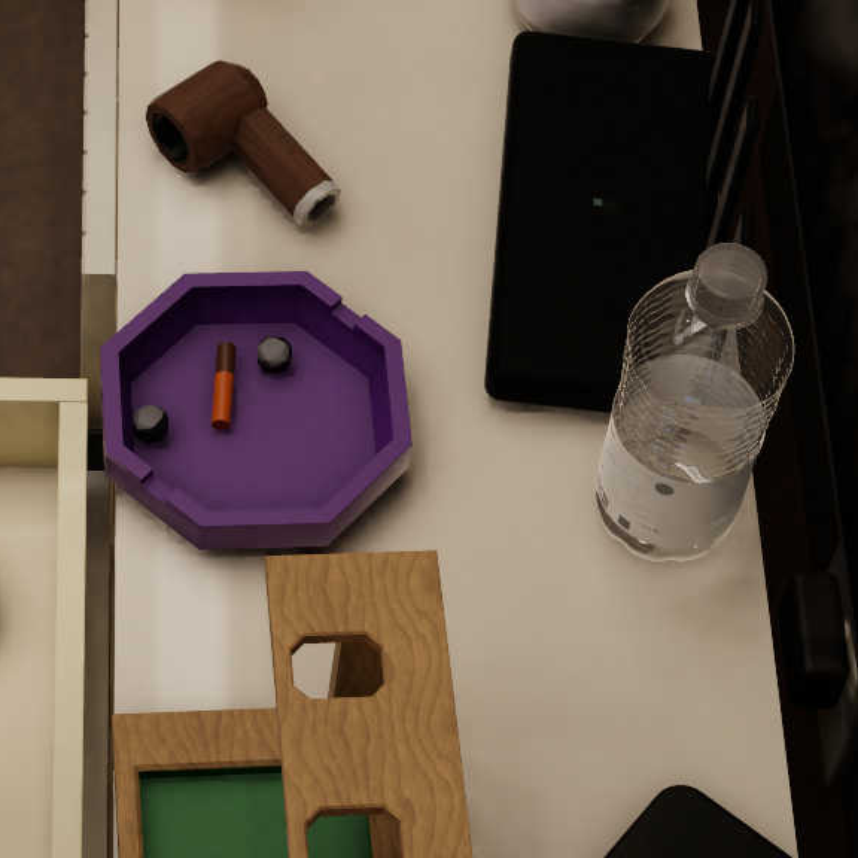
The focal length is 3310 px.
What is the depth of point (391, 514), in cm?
150.1
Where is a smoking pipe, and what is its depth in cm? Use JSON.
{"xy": [218, 125], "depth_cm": 157.4}
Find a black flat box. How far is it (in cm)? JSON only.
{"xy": [592, 170], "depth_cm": 158.5}
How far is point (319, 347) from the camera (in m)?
1.541
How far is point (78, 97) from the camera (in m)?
2.171
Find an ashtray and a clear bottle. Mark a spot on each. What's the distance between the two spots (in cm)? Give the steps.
Ashtray: at (332, 441), depth ≈ 151.3 cm
Clear bottle: at (709, 393), depth ≈ 137.6 cm
Gap across the image ≈ 15.9 cm
Depth gap = 151.3 - 137.6 = 13.7 cm
Total distance = √(gap across the image² + depth gap²) = √(15.9² + 13.7²) = 21.0 cm
